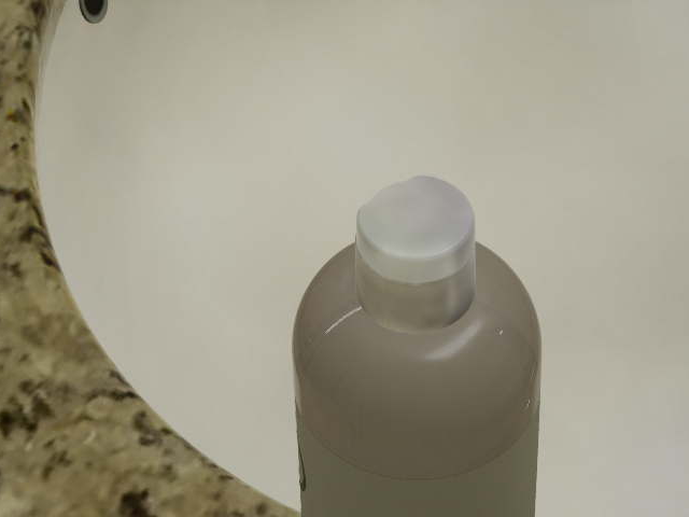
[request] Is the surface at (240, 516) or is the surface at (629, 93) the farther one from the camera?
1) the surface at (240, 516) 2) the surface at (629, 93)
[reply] 2) the surface at (629, 93)
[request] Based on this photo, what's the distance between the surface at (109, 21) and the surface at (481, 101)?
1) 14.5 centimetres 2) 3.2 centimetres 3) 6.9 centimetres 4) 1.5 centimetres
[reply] 1) 14.5 centimetres
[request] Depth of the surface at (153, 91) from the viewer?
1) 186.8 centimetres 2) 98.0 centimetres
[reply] 2) 98.0 centimetres
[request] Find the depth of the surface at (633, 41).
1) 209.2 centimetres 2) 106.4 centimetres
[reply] 2) 106.4 centimetres
